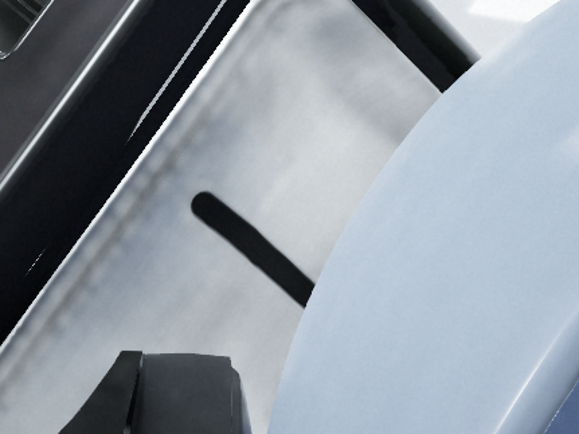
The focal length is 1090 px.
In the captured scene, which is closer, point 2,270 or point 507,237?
point 507,237

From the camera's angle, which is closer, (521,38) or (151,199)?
(521,38)

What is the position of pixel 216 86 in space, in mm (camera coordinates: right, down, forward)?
(-13, -23, 192)

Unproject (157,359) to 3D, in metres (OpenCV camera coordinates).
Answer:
(-0.014, 0.016, 0.119)

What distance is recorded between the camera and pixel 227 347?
0.211m

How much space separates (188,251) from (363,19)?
54mm

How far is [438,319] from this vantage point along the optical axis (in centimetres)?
7.5

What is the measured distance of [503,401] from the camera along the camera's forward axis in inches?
2.60

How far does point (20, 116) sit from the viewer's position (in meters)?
0.202

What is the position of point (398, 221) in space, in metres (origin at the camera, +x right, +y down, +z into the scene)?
(0.009, 0.000, 0.087)

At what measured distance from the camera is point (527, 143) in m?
0.078

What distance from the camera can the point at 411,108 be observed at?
8.69 inches

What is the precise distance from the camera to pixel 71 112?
7.59 inches

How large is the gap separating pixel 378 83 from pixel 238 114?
0.031 metres

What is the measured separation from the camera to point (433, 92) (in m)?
0.219

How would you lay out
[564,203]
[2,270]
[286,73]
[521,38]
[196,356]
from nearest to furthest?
[564,203] < [521,38] < [196,356] < [2,270] < [286,73]

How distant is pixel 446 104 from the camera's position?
0.312ft

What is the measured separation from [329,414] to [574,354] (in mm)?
24

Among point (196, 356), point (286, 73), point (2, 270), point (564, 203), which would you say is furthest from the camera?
point (286, 73)

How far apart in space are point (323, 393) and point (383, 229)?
1.4 centimetres

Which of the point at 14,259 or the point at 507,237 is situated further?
the point at 14,259

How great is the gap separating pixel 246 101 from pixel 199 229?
0.99 inches

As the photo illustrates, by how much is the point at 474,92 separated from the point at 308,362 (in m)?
0.026
